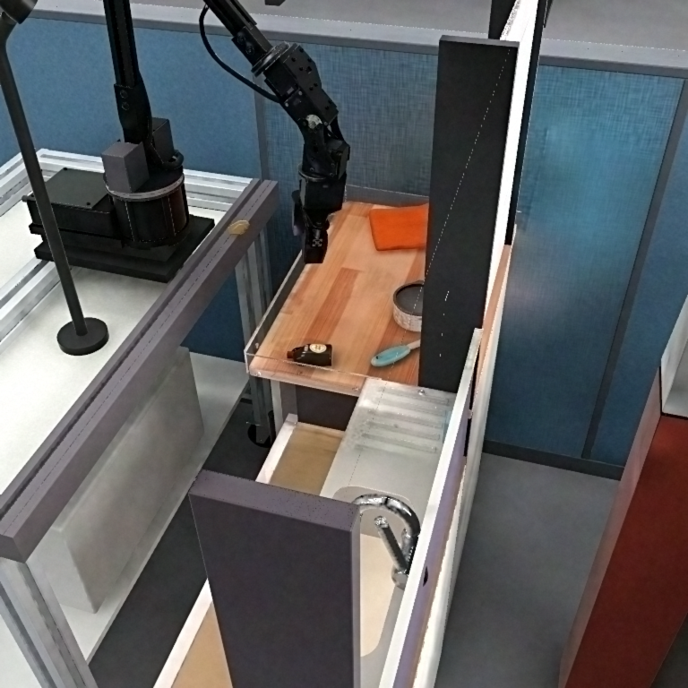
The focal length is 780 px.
Please compare the turquoise handled slotted spatula at 391,356 and the spot at 474,547 and say which is nearer to the camera. Return JSON. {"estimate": "turquoise handled slotted spatula at 391,356"}
Compute the depth of the spot at 113,151 in camera coordinates. Give it in cm. Return JSON. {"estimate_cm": 89.0}
How much farther from the camera is the spot at 210,413 than the spot at 117,460? Give it in cm. Return JSON. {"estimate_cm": 30.8}
What's the range from the camera to the spot at 159,652? Give it in cm. Return JSON. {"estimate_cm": 121.6}
Tell me: the spot at 288,578 or the spot at 196,217, which is nearer the camera? Return JSON. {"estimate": "spot at 288,578"}
